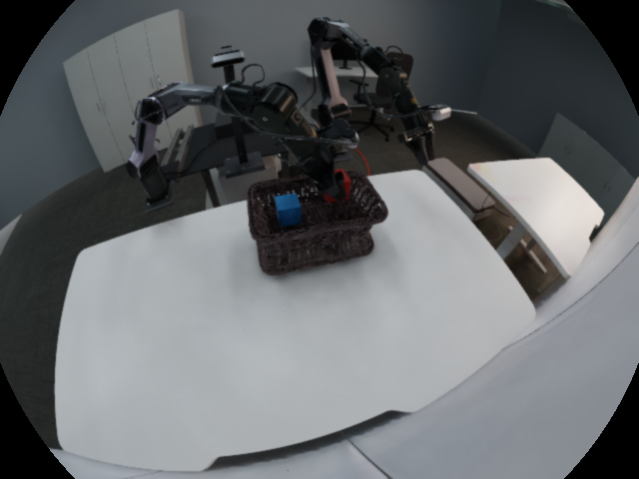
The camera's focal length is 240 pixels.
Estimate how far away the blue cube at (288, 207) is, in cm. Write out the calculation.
Actual size ~ 6.9 cm
Opposite edges: (286, 194), (291, 225)
Size in the image = sqrt((291 - 286)**2 + (225 - 194)**2) = 31 px
Depth = focal length * actual size / size in the image = 240 * 6.9 / 31 = 53.4 cm
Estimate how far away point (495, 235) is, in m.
1.68
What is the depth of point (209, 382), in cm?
37.3
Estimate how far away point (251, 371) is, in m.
0.40
